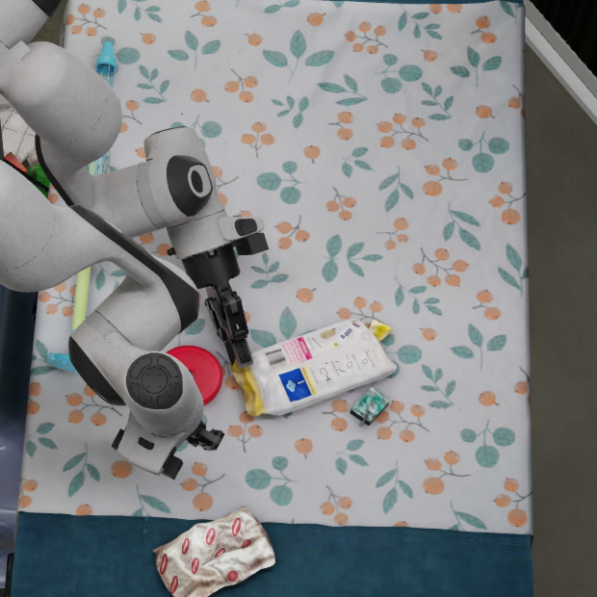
Input: Tell me whether the point at (x=13, y=192) is closer to the camera than the shiny cream snack packet near (x=215, y=546). Answer yes or no.
Output: yes
Input: what is distance between the shiny cream snack packet near (x=215, y=546) and the small green box near (x=379, y=402)
Round it.
Output: about 32 centimetres
Input: How much distance separates the camera from the point at (x=351, y=337)? Round it.
Output: about 318 centimetres
